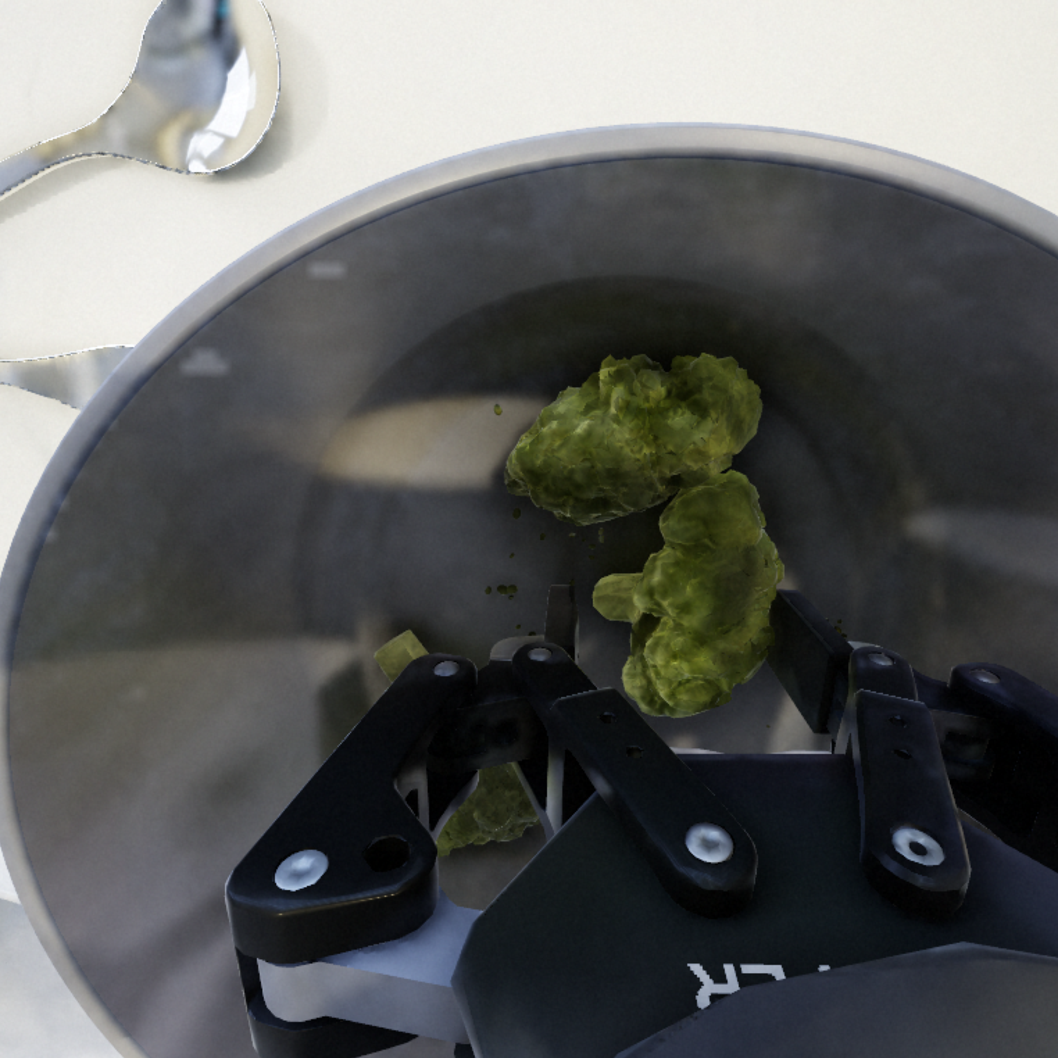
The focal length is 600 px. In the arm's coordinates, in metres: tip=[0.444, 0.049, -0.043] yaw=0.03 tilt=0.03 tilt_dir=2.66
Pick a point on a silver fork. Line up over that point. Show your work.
Silver fork: at (74, 381)
Where the gripper would land: (662, 594)
Error right in the picture ≈ -0.185 m
Error up in the picture ≈ 0.058 m
Picture right, in the arm's axes = (cos(yaw), sin(yaw)) = (cos(0.03), sin(0.03)) = (1.000, 0.030)
Picture up, in the arm's axes = (-sin(yaw), cos(yaw)) = (-0.030, 1.000)
Move = error right · picture right + error up · picture up = -0.185 · (1.000, 0.030) + 0.058 · (-0.030, 1.000) = (-0.187, 0.052) m
New position = tip + move = (0.444, 0.049) + (-0.187, 0.052) = (0.257, 0.101) m
Distance to move = √((-0.187)² + 0.052²) = 0.194 m
Already lined up (within 0.02 m)? 0.194 ≥ 0.02, so no
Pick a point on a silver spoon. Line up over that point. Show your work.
Silver spoon: at (231, 61)
Where the gripper would land: (662, 594)
Error right in the picture ≈ -0.123 m
Error up in the picture ≈ 0.142 m
Picture right, in the arm's axes = (cos(yaw), sin(yaw)) = (cos(0.03), sin(0.03)) = (1.000, 0.030)
Picture up, in the arm's axes = (-sin(yaw), cos(yaw)) = (-0.030, 1.000)
Move = error right · picture right + error up · picture up = -0.123 · (1.000, 0.030) + 0.142 · (-0.030, 1.000) = (-0.127, 0.138) m
New position = tip + move = (0.444, 0.049) + (-0.127, 0.138) = (0.317, 0.187) m
Distance to move = √((-0.127)² + 0.138²) = 0.188 m
Already lined up (within 0.02 m)? 0.188 ≥ 0.02, so no
